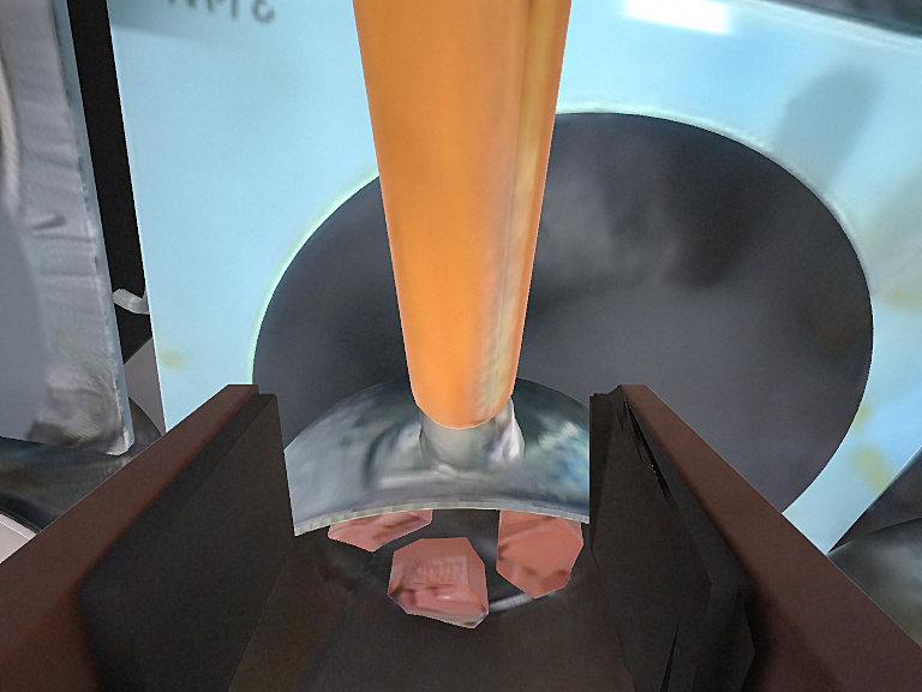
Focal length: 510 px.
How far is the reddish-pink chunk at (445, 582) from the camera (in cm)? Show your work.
Actual size ≈ 4.8 cm
Edge pixels: (388, 582), (486, 582)
Size in the image = 486 - 388 = 98 px
Distance from the camera = focal length × actual size / size in the image = 510 × 4.8 / 98 = 25.0 cm
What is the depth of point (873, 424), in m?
0.217
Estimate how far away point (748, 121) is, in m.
0.155
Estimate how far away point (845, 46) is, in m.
0.144
